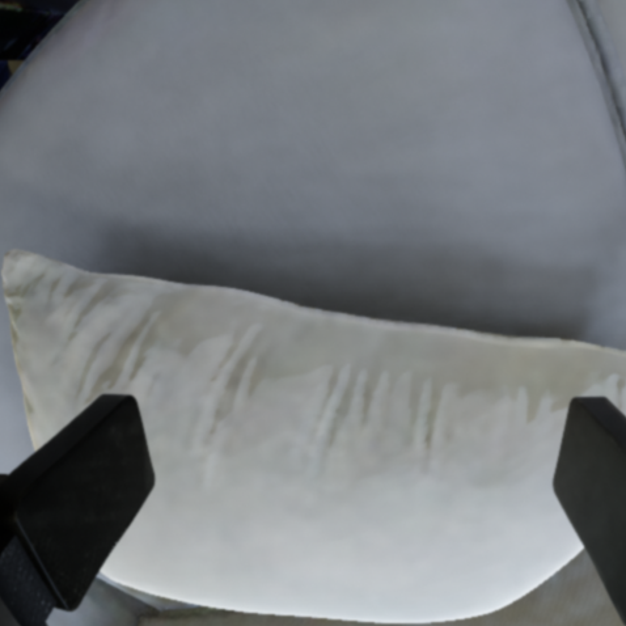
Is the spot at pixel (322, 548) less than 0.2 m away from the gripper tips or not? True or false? True
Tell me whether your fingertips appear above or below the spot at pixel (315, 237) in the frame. Below
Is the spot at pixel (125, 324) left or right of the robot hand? Left
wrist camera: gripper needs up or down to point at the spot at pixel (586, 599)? Down
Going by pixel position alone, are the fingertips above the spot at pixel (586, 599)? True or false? True
